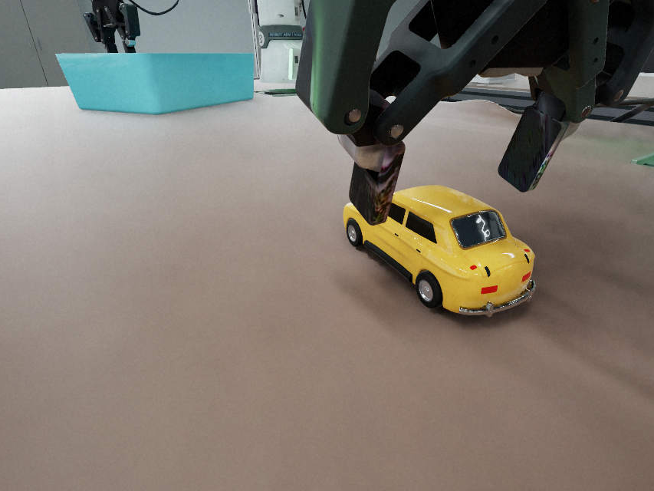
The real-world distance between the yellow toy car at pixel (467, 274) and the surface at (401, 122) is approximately 6.3cm.
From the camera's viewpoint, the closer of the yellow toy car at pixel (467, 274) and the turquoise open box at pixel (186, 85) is the yellow toy car.
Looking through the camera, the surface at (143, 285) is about 19.4cm away.
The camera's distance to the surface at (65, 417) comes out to 12.5cm.
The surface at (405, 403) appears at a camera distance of 12.3cm.
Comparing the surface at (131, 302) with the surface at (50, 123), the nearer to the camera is the surface at (131, 302).
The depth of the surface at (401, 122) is 12.5cm.
